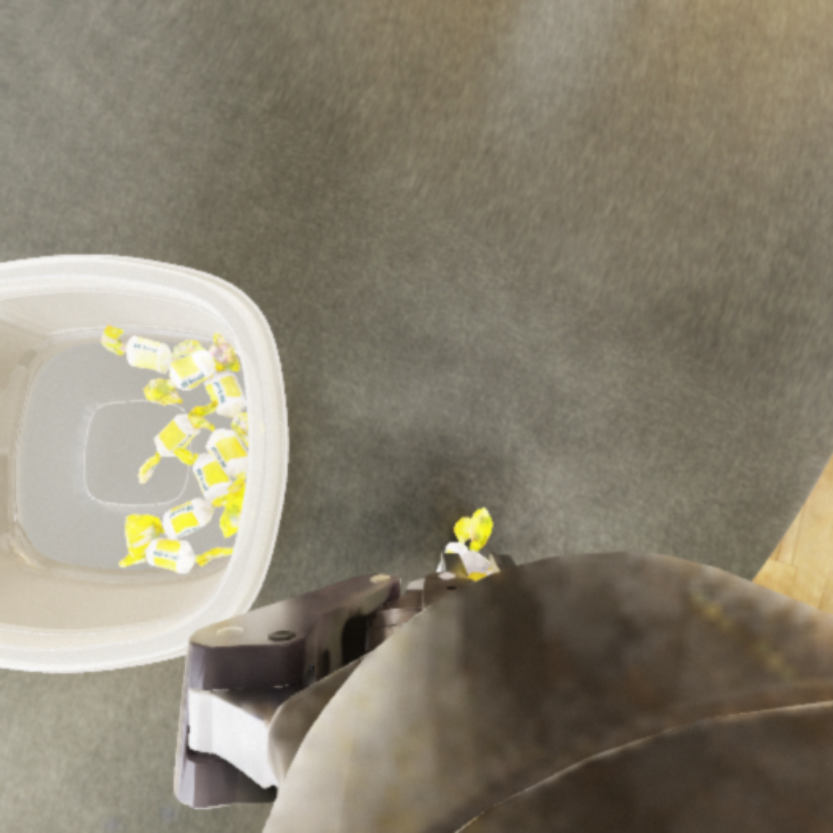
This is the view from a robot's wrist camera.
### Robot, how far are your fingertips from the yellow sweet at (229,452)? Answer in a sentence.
I'd put it at 140 millimeters.

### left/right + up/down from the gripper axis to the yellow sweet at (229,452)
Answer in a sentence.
Go 117 millimeters left and 46 millimeters up.

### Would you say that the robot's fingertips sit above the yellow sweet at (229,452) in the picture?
No.

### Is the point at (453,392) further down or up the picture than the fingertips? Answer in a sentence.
In the picture, the point at (453,392) appears further up.

